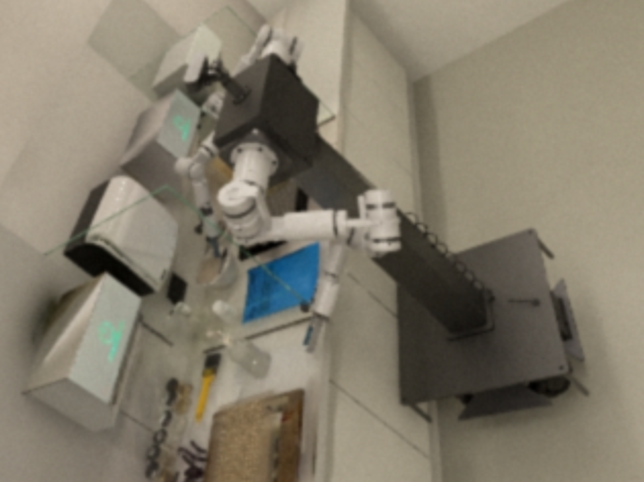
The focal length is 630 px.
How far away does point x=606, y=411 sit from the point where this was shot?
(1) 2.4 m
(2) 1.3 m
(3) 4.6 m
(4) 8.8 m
1
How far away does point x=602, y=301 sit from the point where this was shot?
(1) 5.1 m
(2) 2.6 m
2
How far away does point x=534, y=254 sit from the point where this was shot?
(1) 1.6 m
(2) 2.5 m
2
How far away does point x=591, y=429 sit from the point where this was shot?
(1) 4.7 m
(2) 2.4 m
2
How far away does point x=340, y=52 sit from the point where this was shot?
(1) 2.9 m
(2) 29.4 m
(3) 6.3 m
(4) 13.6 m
1
